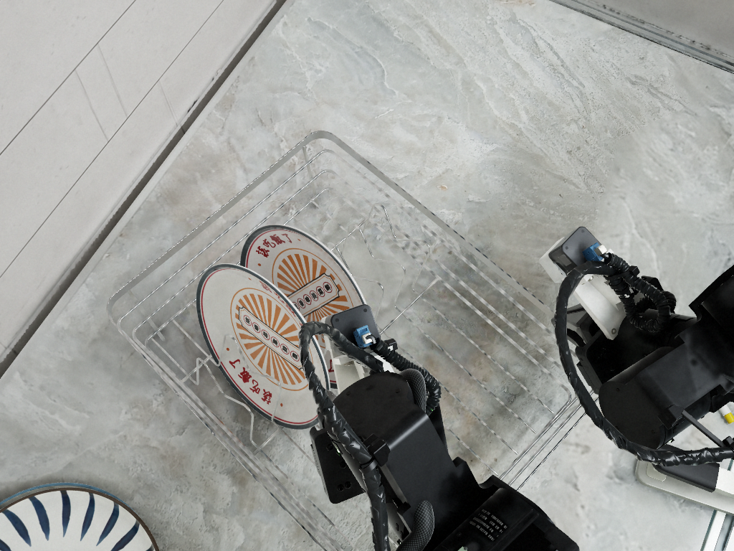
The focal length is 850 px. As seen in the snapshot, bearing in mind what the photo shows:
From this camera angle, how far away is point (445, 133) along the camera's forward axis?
1044mm

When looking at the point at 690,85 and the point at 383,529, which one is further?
the point at 690,85

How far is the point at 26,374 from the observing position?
896mm

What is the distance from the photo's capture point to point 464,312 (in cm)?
94.0

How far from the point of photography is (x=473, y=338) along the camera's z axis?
92.7 centimetres

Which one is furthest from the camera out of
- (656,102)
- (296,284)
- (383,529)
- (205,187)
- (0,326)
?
(656,102)

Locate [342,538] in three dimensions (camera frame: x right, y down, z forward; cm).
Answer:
(-2.4, 25.8, 83.2)

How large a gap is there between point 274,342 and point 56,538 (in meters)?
0.278

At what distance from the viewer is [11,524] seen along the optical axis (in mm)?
810

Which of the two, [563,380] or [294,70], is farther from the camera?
[294,70]

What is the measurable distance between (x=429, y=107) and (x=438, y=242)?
7.51 inches

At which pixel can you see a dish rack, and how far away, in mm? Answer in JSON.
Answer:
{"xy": [574, 410], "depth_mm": 807}

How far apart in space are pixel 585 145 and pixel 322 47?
0.358 meters

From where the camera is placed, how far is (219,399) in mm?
890

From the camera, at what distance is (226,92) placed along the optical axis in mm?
1062

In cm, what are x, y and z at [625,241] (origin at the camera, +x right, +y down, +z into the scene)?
(30.0, -4.0, 98.4)

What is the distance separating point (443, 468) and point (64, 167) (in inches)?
22.30

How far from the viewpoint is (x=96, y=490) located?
82.2 centimetres
